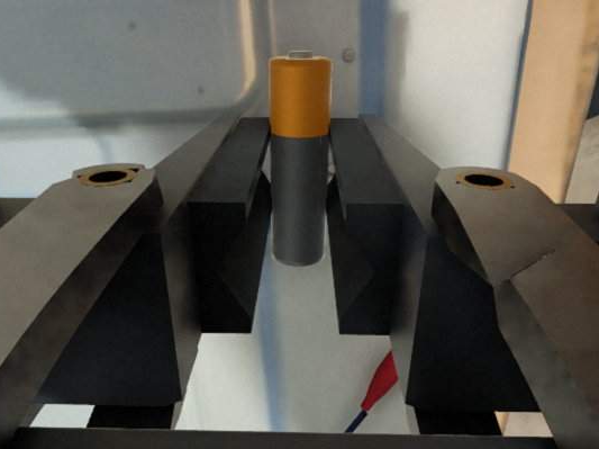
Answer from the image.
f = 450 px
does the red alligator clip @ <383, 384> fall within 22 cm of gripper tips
Yes.
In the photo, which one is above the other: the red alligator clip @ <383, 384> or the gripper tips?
The gripper tips.
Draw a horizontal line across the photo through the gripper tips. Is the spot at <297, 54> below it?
No.
